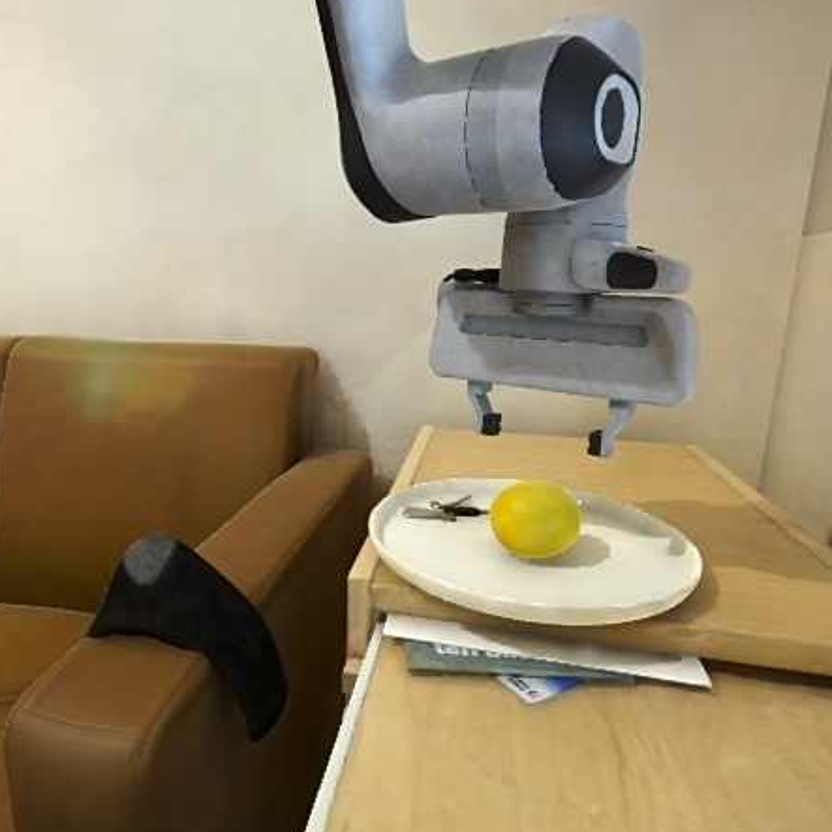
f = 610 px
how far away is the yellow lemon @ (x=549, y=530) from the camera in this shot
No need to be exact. 19 in
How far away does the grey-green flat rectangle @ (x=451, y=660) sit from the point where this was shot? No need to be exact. 17 in
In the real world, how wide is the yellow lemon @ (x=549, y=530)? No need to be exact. 3 in
